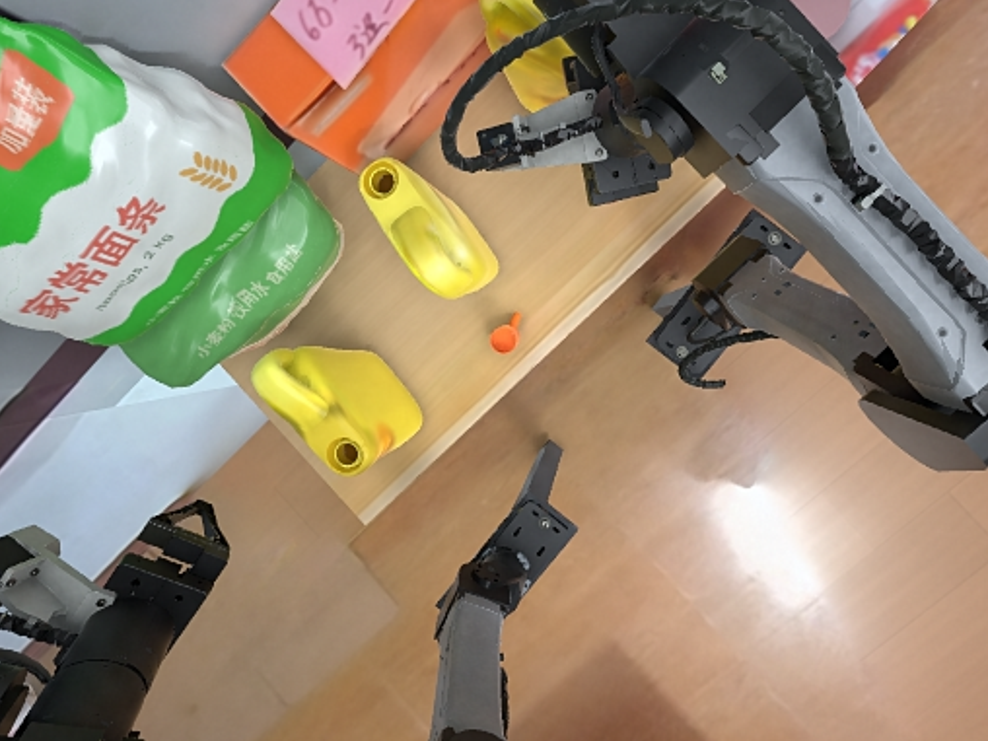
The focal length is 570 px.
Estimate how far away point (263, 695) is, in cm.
160.4
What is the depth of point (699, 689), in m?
1.465
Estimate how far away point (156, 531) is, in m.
0.431
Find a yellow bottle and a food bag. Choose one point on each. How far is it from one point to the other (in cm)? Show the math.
Yellow bottle: at (343, 403), depth ≈ 59.2 cm
Food bag: at (253, 284), depth ≈ 59.2 cm
Difference across the image ≈ 15.4 cm
Depth difference = 59.2 − 59.2 = 0.0 cm
Distance = √(difference across the image² + depth difference²) = √(15.4² + 0.0²) = 15.4 cm
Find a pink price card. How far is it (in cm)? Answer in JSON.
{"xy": [321, 2], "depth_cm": 50.3}
